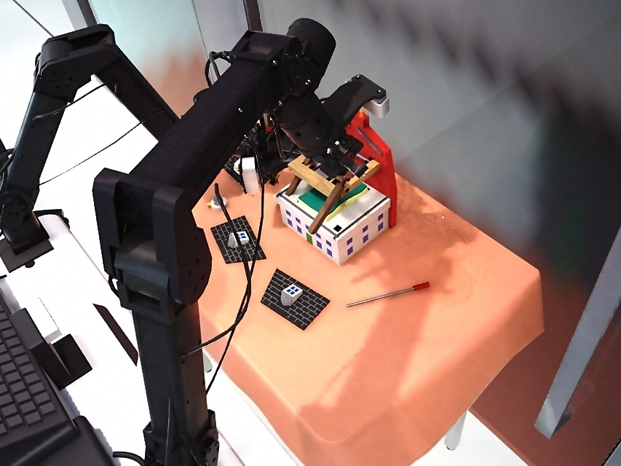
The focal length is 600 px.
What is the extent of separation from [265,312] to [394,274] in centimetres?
22.6

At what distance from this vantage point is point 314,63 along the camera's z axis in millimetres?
696

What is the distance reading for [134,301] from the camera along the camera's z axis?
552 millimetres

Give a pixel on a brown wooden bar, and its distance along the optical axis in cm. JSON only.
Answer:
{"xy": [313, 226], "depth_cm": 88.0}

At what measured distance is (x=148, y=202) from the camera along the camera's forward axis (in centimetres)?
50.2

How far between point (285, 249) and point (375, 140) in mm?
255

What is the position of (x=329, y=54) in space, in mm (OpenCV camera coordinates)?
(22, -213, 716)

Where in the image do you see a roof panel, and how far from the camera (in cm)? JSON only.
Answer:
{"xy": [279, 294], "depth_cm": 100.4}

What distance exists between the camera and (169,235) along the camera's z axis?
1.595ft

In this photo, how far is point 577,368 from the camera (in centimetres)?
98.6

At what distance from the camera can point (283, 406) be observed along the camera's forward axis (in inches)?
34.85

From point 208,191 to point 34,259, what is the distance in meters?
0.347

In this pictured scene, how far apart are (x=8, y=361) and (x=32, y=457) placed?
14.4 cm

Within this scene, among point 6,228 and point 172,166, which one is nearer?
point 172,166

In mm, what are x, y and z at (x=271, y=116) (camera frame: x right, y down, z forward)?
(-46, -135, 693)

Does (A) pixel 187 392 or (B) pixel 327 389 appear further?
(B) pixel 327 389

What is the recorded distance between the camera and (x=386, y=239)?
42.11 inches

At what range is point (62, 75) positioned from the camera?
86.9cm

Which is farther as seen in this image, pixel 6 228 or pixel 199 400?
pixel 6 228
